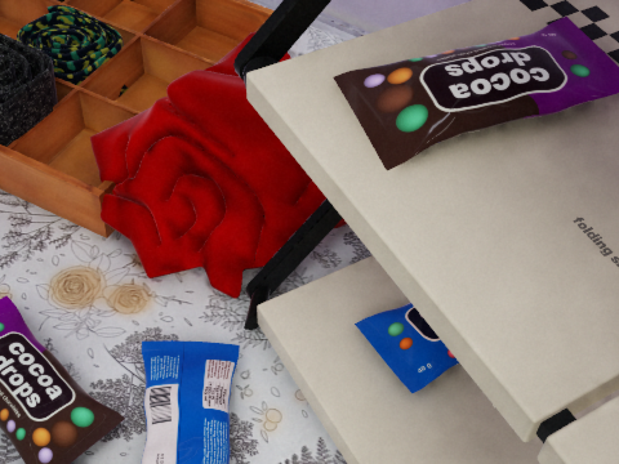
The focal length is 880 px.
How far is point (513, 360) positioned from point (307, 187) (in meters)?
0.34

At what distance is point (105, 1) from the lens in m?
0.85

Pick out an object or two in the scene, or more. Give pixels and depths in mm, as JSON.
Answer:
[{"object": "blue candy bag", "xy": [186, 427], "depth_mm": 560}, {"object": "brown purple candy bag", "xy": [13, 398], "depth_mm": 571}]

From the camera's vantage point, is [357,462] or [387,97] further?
[357,462]

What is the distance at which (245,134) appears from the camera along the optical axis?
63.6cm

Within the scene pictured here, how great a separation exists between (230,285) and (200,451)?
13.7cm

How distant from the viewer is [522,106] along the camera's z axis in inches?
16.81

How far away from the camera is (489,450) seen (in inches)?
21.43

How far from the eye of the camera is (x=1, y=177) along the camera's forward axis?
27.53 inches

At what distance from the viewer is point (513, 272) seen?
1.226 feet

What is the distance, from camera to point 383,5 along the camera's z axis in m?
0.85

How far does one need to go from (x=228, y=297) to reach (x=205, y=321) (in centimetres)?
2.7

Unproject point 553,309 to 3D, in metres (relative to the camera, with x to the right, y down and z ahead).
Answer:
(0.102, 0.032, 0.361)

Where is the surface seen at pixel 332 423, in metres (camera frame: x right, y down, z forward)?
(0.014, 0.121, 0.555)

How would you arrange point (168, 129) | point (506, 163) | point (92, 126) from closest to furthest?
point (506, 163) < point (168, 129) < point (92, 126)

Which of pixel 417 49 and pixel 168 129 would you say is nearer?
pixel 417 49

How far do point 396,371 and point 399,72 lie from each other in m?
0.21

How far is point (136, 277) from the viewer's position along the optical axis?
66.2 cm
